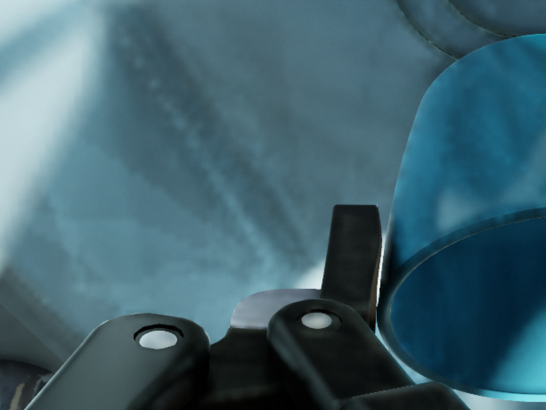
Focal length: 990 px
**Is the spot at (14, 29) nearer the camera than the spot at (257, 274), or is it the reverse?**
The spot at (14, 29)

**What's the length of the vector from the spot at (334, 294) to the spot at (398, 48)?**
0.073 m

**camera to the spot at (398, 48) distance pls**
0.189 m

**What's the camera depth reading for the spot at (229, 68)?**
0.196 m

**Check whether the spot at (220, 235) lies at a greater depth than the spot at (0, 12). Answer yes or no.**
Yes

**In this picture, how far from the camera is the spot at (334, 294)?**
0.133 m

